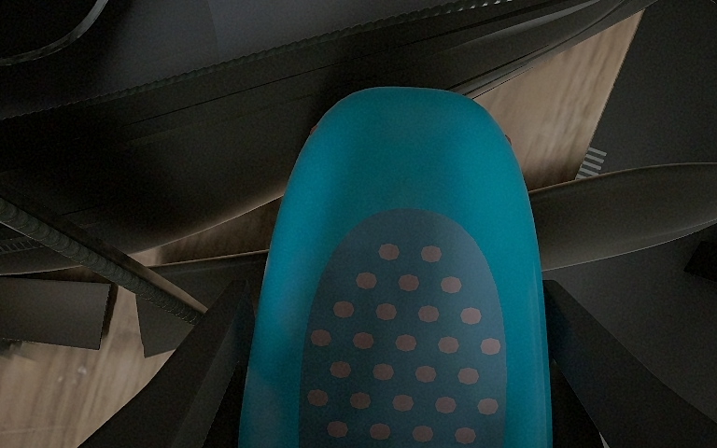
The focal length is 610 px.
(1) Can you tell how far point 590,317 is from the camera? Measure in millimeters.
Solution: 100 mm
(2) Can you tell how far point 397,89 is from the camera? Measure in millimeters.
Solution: 106 mm
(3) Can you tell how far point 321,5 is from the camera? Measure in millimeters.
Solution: 157 mm
